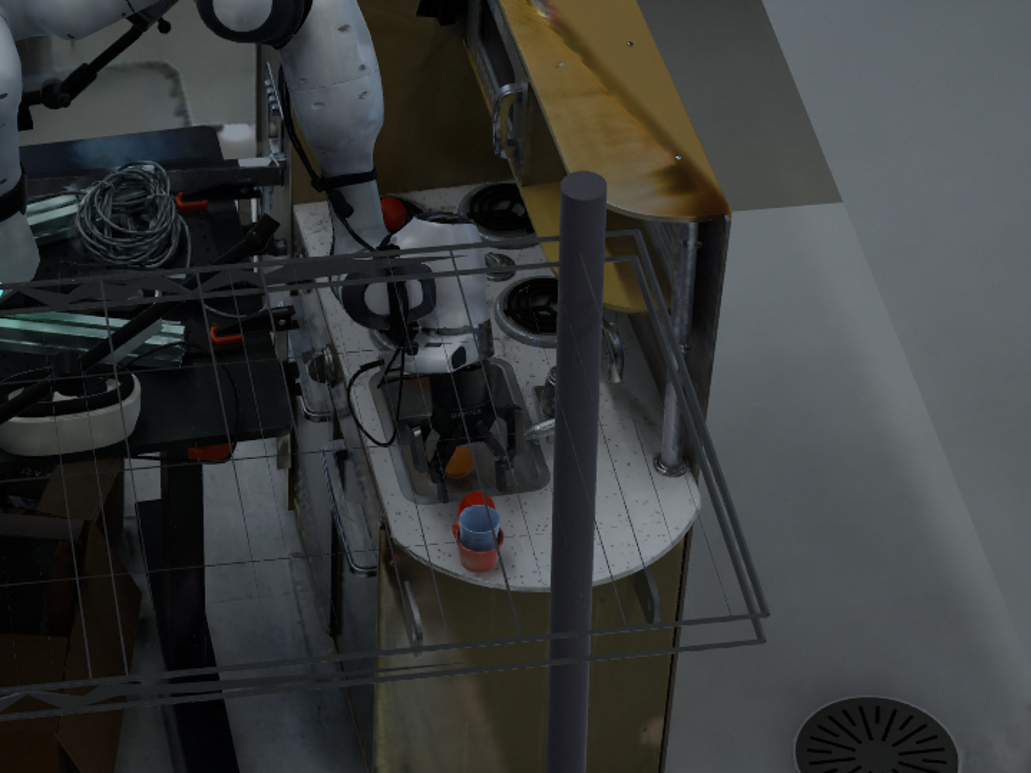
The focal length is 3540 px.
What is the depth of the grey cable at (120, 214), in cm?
440.8
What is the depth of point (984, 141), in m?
5.785
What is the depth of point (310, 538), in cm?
498.5
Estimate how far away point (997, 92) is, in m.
5.883
